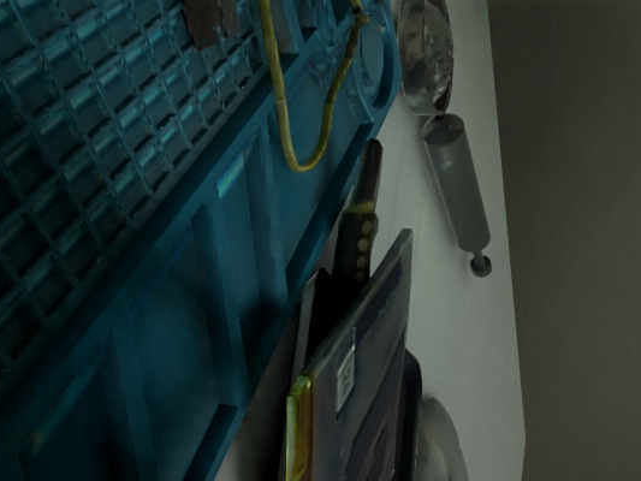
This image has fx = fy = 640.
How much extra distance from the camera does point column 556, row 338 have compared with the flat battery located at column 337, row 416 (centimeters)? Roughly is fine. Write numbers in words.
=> fifty-six centimetres
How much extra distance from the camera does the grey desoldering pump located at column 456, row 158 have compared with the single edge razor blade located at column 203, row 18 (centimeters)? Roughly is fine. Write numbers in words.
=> seventeen centimetres
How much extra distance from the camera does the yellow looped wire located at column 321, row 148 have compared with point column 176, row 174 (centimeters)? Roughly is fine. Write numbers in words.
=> six centimetres
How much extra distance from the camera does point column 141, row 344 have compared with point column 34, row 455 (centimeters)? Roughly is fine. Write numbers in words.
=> two centimetres
